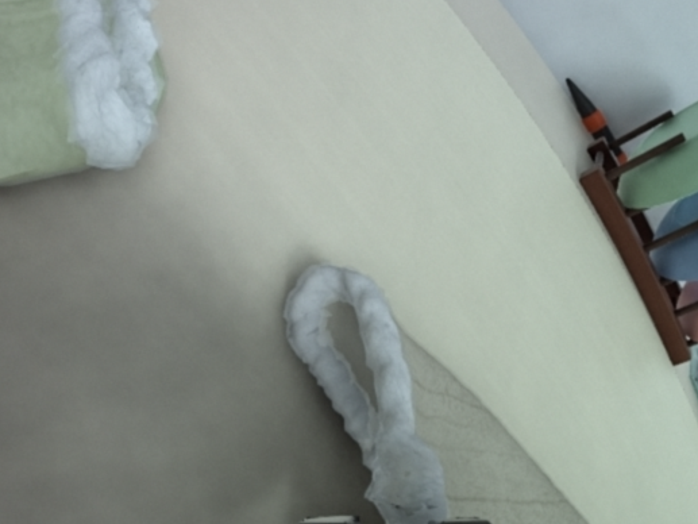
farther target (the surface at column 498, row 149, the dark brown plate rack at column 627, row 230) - The dark brown plate rack at column 627, row 230
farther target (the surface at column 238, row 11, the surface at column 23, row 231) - The surface at column 238, row 11
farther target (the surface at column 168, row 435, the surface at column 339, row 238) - The surface at column 339, row 238
